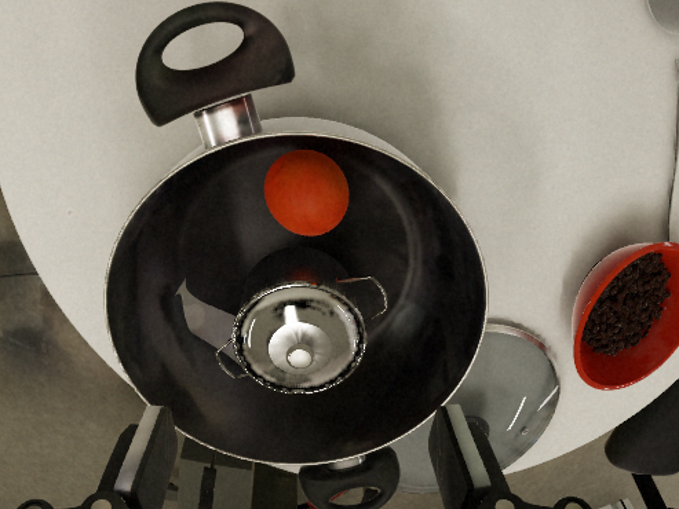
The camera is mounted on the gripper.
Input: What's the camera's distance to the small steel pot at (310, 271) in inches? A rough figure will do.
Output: approx. 12 inches
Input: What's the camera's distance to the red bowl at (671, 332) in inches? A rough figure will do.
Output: approx. 15 inches
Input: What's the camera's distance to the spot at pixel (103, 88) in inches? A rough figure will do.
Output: approx. 12 inches
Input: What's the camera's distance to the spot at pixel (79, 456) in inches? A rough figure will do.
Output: approx. 57 inches
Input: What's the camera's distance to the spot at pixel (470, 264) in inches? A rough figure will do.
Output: approx. 12 inches
